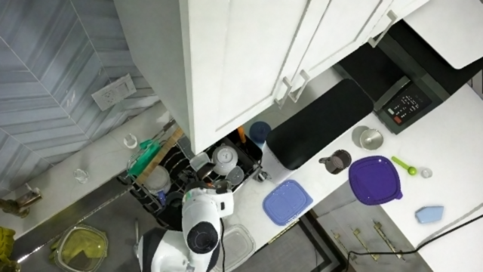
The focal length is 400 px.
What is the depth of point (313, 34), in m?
0.82
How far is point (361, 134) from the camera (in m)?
1.51
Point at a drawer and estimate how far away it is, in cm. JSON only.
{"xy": [325, 219], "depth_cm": 207.8}
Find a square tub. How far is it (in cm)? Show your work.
Pixel: (81, 251)
Edge pixels: (58, 242), (104, 257)
Size in the image = √((104 − 58)² + (257 − 242)²) = 48 px
Real size ≈ 17.3 cm
Distance from the camera = focal length × real size ÷ size in the image = 400 × 17.3 ÷ 48 = 144.2 cm
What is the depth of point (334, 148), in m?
1.49
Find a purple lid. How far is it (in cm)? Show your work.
Pixel: (373, 187)
Edge pixels: (368, 156), (380, 204)
Size in the image = √((380 − 368)² + (204 − 156)²) = 49 px
Real size ≈ 17.7 cm
Distance from the camera = focal length × real size ÷ size in the image = 400 × 17.7 ÷ 49 = 144.5 cm
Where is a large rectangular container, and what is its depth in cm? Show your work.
Pixel: (310, 125)
Edge pixels: (306, 106), (333, 141)
Size in the image = √((333 − 306)² + (141 − 106)²) = 44 px
Real size ≈ 13.5 cm
Distance from the camera = focal length × real size ÷ size in the image = 400 × 13.5 ÷ 44 = 122.7 cm
